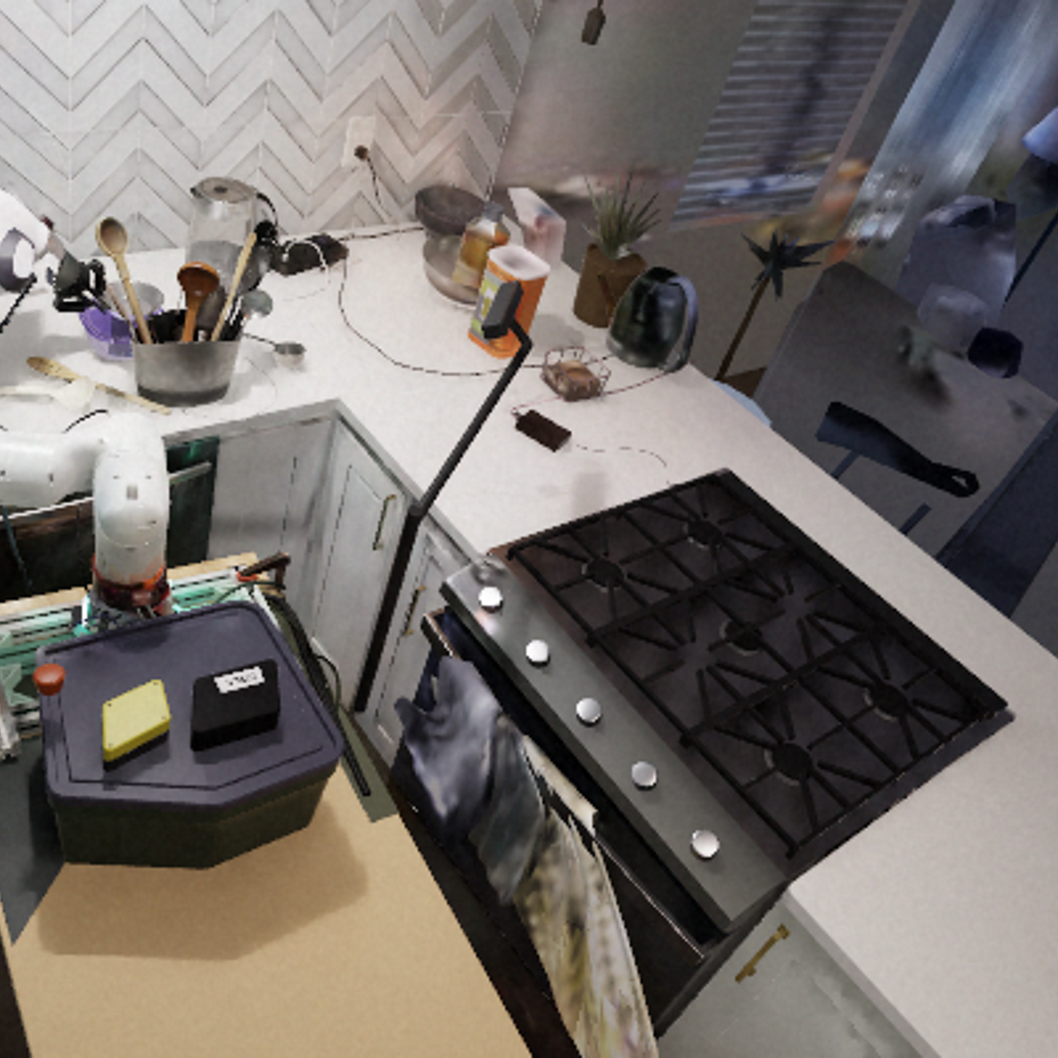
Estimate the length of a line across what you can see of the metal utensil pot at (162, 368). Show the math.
Real size ≈ 19.5 cm
Opposite edges: (132, 347), (232, 372)
Apparent size = √((232 - 132)² + (372 - 347)²) = 103 px
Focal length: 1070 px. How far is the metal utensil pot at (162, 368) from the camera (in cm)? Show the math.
Distance = focal length · real size / apparent size = 1070 · 19.5 / 103 = 202.6 cm
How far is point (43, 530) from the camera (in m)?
2.020
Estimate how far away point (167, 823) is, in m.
1.486
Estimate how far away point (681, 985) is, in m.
1.740
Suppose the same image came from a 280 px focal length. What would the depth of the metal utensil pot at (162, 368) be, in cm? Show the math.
Distance = focal length · real size / apparent size = 280 · 19.5 / 103 = 53.0 cm
